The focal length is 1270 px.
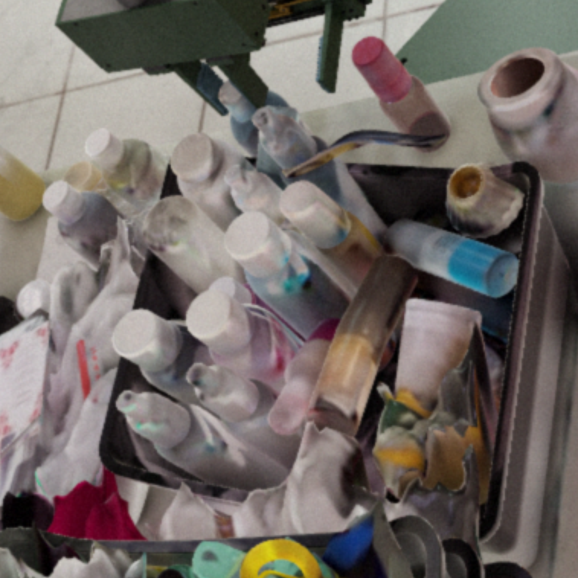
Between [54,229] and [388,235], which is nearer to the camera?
[388,235]

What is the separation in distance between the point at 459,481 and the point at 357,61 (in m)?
0.37

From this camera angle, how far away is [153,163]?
46.26 inches

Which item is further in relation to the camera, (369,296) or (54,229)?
(54,229)

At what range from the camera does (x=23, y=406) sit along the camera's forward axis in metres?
1.11

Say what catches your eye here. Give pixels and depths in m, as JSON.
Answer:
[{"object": "black bottle tray", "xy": [540, 324], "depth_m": 0.926}]

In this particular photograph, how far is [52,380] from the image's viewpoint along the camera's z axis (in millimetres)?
1128

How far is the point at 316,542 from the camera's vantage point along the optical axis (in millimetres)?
730

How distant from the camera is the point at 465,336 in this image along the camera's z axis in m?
0.88

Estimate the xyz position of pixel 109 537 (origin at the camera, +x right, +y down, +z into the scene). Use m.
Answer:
(-0.141, 0.194, 0.996)

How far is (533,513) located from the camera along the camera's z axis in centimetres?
91.1

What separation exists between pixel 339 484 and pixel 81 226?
41.7 centimetres

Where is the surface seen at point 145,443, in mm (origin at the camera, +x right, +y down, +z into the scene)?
(-113, 122, 1009)

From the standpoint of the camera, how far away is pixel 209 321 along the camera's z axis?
0.91 metres

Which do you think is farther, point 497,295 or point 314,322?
point 314,322

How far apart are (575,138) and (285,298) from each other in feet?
0.85

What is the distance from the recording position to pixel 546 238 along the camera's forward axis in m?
0.94

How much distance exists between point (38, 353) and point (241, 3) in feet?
1.21
